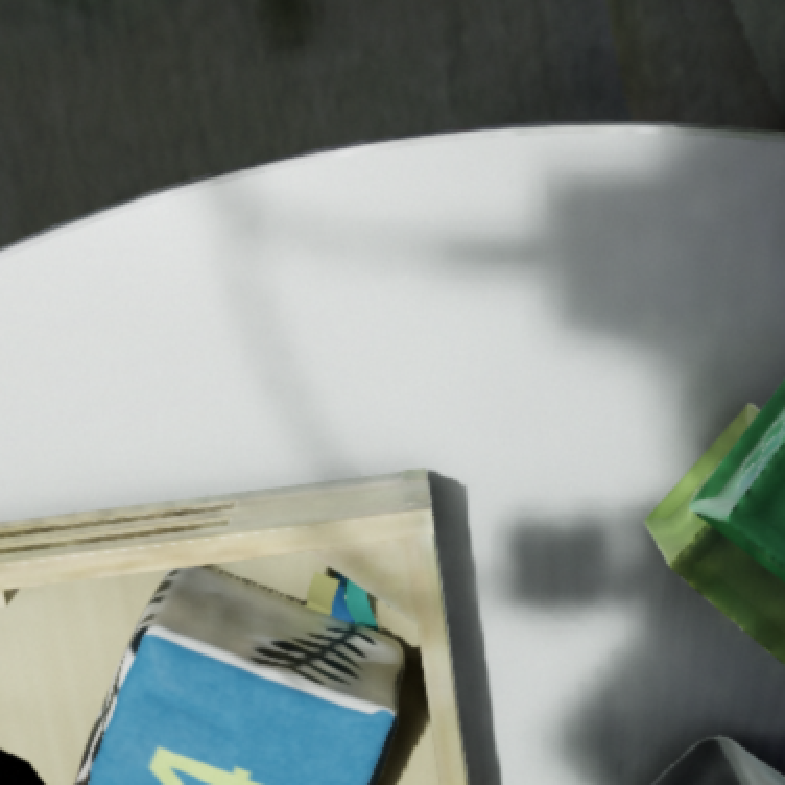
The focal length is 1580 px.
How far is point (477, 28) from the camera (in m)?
1.19
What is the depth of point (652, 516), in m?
0.53
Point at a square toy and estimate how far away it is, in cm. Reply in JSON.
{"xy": [284, 727], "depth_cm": 45.6}
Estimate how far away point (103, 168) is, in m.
1.20
